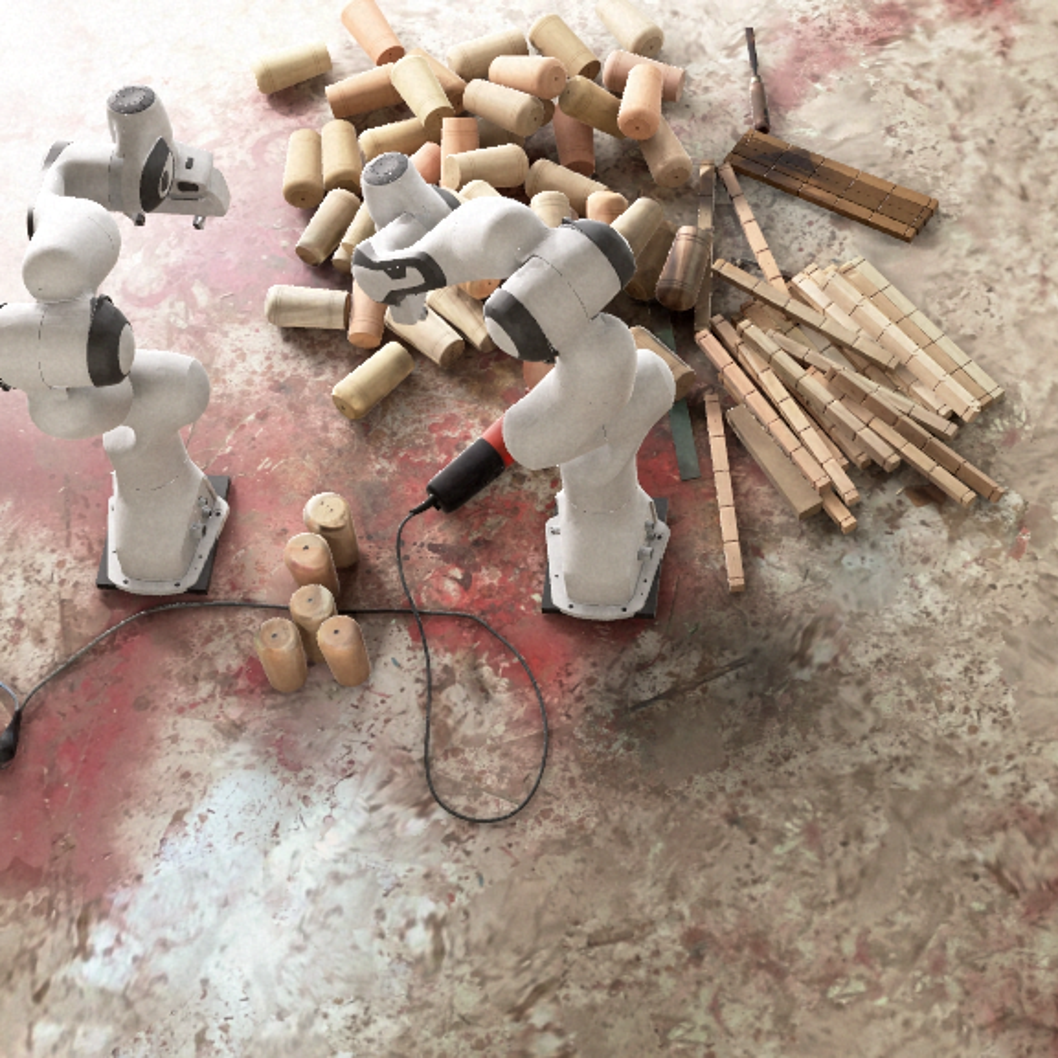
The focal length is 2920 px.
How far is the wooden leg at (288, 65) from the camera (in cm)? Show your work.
Actual size: about 13.5 cm
Opposite edges: (252, 77), (328, 52)
Size in the image = sqrt((328 - 252)^2 + (77 - 52)^2) = 80 px
Distance = focal length * actual size / size in the image = 2920 * 13.5 / 80 = 492.8 cm
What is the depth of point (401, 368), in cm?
454.8
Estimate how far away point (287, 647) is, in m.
4.204
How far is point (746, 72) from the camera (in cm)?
487.4
